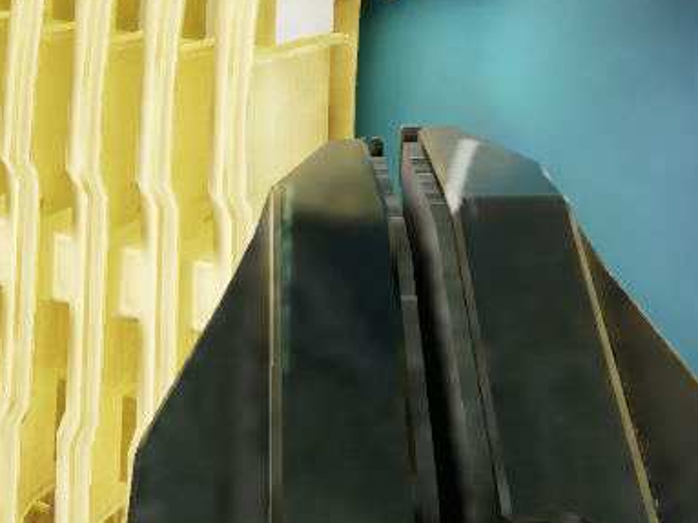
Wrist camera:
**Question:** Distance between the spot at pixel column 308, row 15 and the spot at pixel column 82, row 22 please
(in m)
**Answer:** 0.024 metres

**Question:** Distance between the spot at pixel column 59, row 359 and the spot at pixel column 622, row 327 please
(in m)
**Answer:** 0.089 metres

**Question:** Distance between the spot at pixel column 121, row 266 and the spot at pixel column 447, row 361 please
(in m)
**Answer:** 0.069 metres

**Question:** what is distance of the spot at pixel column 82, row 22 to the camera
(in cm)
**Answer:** 12.2 centimetres

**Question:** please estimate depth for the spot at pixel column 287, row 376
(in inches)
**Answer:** 2.6 inches

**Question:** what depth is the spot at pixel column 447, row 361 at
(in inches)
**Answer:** 2.8 inches

